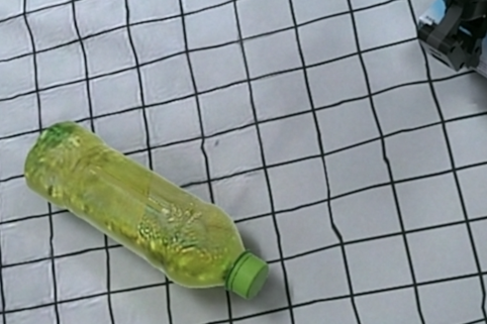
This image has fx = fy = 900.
**Quick one: depth of the green clear bottle located at (208, 243) in meters?**
approx. 0.650 meters

**How wide is the green clear bottle located at (208, 243) from the gripper's point of view in meters?**
approx. 0.060 meters

**Please tell me how long the green clear bottle located at (208, 243) is. In meters, please.**
approx. 0.188 meters

